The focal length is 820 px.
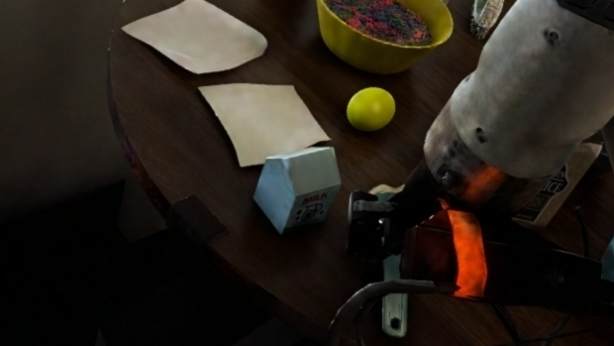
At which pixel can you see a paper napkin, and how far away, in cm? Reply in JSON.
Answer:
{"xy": [258, 133], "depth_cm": 82.8}

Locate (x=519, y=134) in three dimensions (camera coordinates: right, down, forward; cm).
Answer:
(12.9, -2.3, 49.7)

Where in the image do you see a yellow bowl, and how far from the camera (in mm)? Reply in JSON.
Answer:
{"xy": [349, 45], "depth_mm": 938}

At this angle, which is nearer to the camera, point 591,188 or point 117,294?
point 591,188

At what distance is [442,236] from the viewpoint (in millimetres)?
532

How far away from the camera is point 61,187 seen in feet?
6.042

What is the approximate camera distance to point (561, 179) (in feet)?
2.633

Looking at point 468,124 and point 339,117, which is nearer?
point 468,124

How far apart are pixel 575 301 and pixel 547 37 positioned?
19.3cm

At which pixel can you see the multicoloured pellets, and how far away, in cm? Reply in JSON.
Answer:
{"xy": [421, 32], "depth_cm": 100.7}

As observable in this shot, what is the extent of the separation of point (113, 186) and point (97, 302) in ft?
0.899

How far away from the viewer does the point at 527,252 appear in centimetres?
54.5

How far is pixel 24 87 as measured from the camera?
5.098 ft

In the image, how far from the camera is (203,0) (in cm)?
97.1

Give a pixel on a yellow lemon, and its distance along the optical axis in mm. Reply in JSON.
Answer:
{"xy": [360, 115], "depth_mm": 862}

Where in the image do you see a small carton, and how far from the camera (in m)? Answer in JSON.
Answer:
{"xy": [299, 195], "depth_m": 0.714}

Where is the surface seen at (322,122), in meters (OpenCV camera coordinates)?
(0.017, -0.054, 0.884)

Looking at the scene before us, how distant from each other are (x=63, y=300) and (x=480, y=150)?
60.97 inches

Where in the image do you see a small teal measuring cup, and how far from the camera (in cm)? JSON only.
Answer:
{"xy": [396, 305], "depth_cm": 71.0}

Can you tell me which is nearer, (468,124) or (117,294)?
(468,124)

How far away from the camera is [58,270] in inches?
76.27

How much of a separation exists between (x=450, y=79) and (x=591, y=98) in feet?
1.841

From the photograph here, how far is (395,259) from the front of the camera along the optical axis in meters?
0.732
